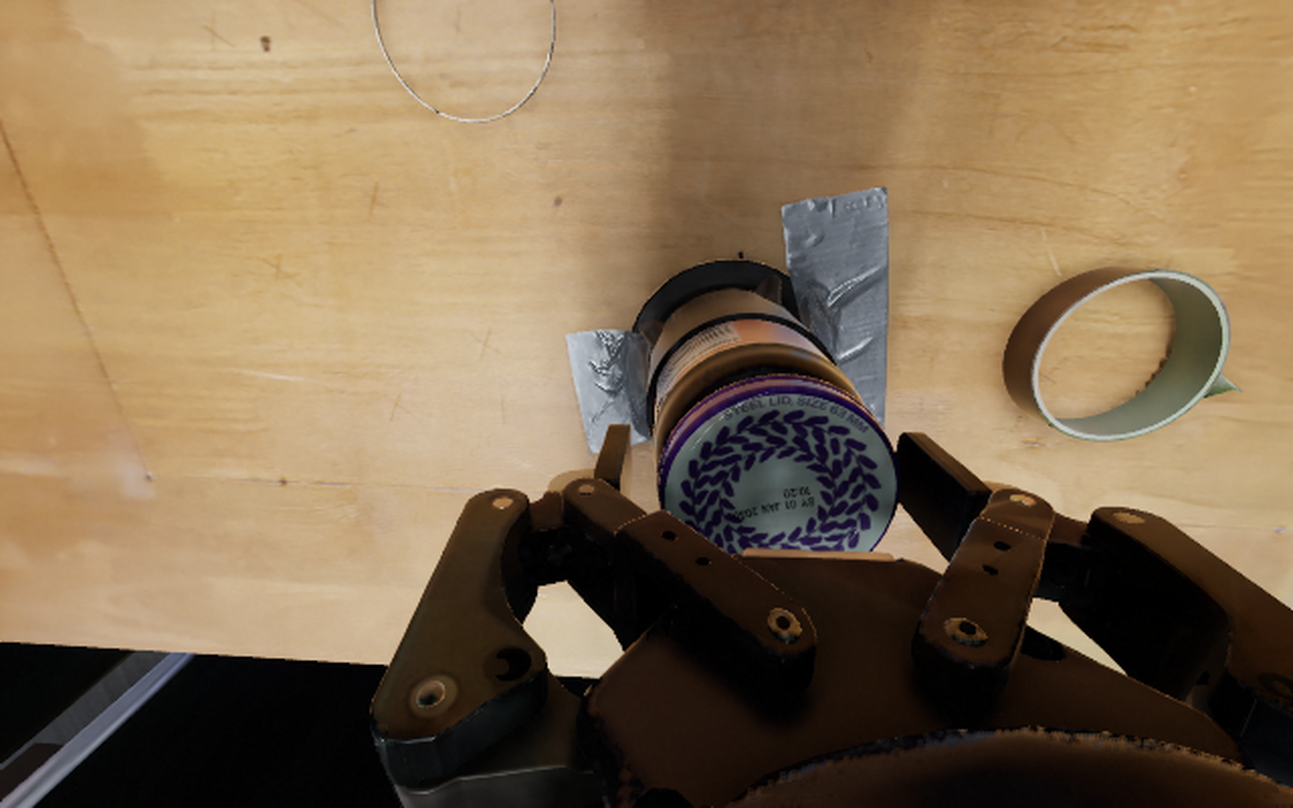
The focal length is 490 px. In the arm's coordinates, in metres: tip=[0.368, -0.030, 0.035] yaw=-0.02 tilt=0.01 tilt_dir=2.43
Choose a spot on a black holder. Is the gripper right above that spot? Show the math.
Black holder: pixel (661, 310)
Spot straight below the gripper: (727, 366)
Error right in the picture ≈ -0.035 m
Error up in the picture ≈ 0.028 m
Picture right, in the arm's axes = (cos(yaw), sin(yaw)) = (cos(-0.02), sin(-0.02)) = (1.000, -0.020)
Picture up, in the arm's axes = (-sin(yaw), cos(yaw)) = (0.020, 1.000)
Move = error right · picture right + error up · picture up = -0.035 · (1.000, -0.020) + 0.028 · (0.020, 1.000) = (-0.034, 0.029) m
Goal = tip + move = (0.368, -0.030) + (-0.034, 0.029) = (0.334, -0.001) m
Length of the move = √((-0.034)² + 0.029²) = 0.045 m
Lined up (within 0.02 m)? 0.045 ≥ 0.02, so no
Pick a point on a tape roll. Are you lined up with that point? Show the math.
Tape roll: pixel (1162, 396)
Spot straight below the gripper: (727, 366)
Error right in the picture ≈ 0.213 m
Error up in the picture ≈ -0.009 m
Picture right, in the arm's axes = (cos(yaw), sin(yaw)) = (cos(-0.02), sin(-0.02)) = (1.000, -0.020)
Picture up, in the arm's axes = (-sin(yaw), cos(yaw)) = (0.020, 1.000)
Move = error right · picture right + error up · picture up = 0.213 · (1.000, -0.020) + (-0.009) · (0.020, 1.000) = (0.213, -0.013) m
Goal = tip + move = (0.368, -0.030) + (0.213, -0.013) = (0.581, -0.043) m
Length of the move = √(0.213² + (-0.013)²) = 0.213 m
Lined up (within 0.02 m)? 0.213 ≥ 0.02, so no
